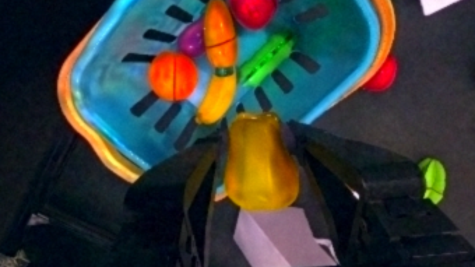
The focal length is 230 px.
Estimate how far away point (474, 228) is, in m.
0.41
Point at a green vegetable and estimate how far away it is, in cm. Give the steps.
Location: (253, 78)
Endpoints: (250, 85), (297, 38)
Size in the image = sqrt((297 - 250)^2 + (85 - 38)^2) = 66 px
Real size: about 8.1 cm
Distance from the camera = focal length * real size / size in the image = 230 * 8.1 / 66 = 28.2 cm
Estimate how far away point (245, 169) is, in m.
0.14
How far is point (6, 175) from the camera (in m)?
0.27
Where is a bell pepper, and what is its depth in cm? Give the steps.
Location: (256, 157)
Endpoints: (261, 116), (261, 209)
Size in the image = 209 - 116 = 93 px
Real size: about 5.5 cm
Distance from the camera = focal length * real size / size in the image = 230 * 5.5 / 93 = 13.6 cm
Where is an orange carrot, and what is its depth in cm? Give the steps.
Location: (220, 53)
Endpoints: (211, 64), (237, 54)
Size in the image = sqrt((237 - 211)^2 + (64 - 54)^2) = 28 px
Real size: about 3.2 cm
Distance from the camera = focal length * real size / size in the image = 230 * 3.2 / 28 = 26.3 cm
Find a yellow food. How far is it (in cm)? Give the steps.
Location: (220, 91)
Endpoints: (207, 91), (231, 101)
Size in the image = sqrt((231 - 207)^2 + (101 - 91)^2) = 26 px
Real size: about 3.5 cm
Distance from the camera = focal length * real size / size in the image = 230 * 3.5 / 26 = 31.0 cm
